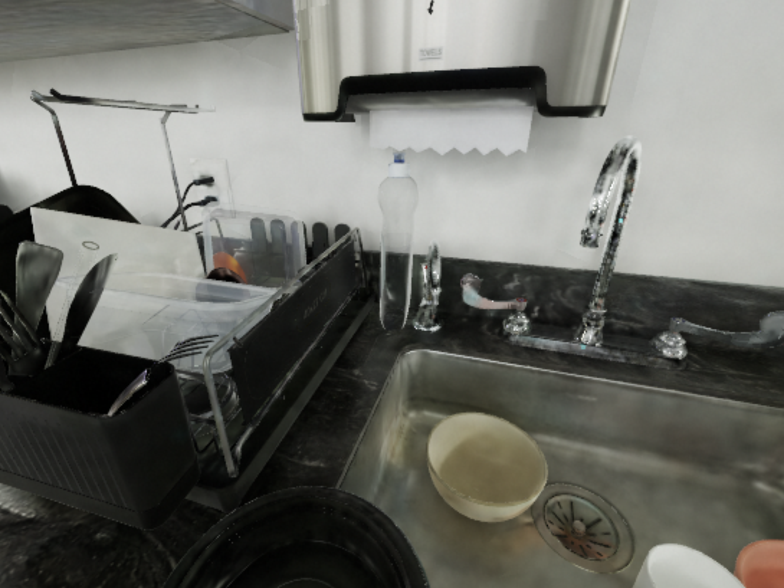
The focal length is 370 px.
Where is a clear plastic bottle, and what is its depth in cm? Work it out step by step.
Location: (396, 197)
Edge pixels: (397, 177), (397, 330)
Span in the image = 330 - 177 = 153 px
Physical span ≈ 24.1 cm
Depth = focal length × physical span / span in the image = 370 × 24.1 / 153 = 58.3 cm
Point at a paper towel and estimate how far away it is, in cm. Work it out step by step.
Location: (515, 120)
Edge pixels: (369, 130), (529, 130)
Span in the image = 529 - 369 = 160 px
Physical span ≈ 19.3 cm
Depth = focal length × physical span / span in the image = 370 × 19.3 / 160 = 44.6 cm
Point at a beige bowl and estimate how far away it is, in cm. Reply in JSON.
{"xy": [488, 453], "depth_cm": 54.1}
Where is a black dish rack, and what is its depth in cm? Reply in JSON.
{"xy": [236, 453], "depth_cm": 31.9}
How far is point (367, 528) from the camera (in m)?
0.284
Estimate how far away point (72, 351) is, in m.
0.290
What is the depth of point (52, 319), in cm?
36.0
